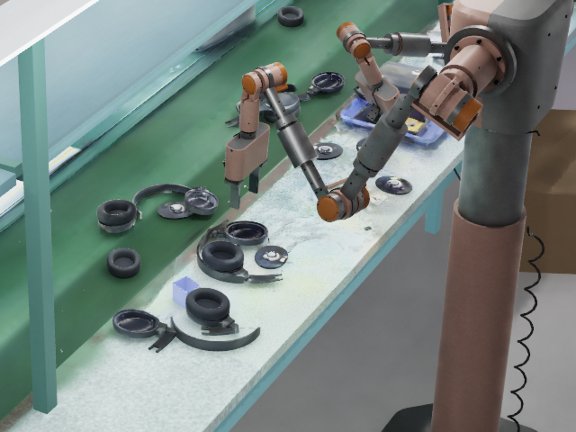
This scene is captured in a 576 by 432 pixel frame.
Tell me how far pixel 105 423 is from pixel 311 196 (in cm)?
103.3

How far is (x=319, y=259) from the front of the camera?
4325 mm

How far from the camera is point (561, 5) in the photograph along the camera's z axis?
4.078 metres

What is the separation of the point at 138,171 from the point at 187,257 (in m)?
0.423

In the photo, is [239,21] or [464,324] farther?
[239,21]

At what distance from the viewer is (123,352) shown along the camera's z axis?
397.9 cm

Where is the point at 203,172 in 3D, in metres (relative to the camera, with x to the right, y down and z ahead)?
(-0.216, -0.112, 4.653)

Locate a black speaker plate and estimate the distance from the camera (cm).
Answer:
[394, 182], 462.0 cm

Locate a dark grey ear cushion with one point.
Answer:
[286, 13]

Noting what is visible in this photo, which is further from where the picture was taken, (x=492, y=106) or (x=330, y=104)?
(x=330, y=104)

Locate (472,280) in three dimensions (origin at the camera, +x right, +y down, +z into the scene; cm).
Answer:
(44.7, 15.6, 441.6)

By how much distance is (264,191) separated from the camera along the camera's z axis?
15.036ft

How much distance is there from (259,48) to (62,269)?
1.269 m

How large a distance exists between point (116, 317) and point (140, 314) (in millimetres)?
57

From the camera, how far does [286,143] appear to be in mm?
4032

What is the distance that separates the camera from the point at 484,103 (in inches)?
161.74

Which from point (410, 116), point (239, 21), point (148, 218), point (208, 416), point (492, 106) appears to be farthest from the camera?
point (239, 21)

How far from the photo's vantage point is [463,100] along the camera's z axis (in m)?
3.819

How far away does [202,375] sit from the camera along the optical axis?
391.8 cm

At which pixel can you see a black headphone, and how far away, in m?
(216, 266), 4.209 m
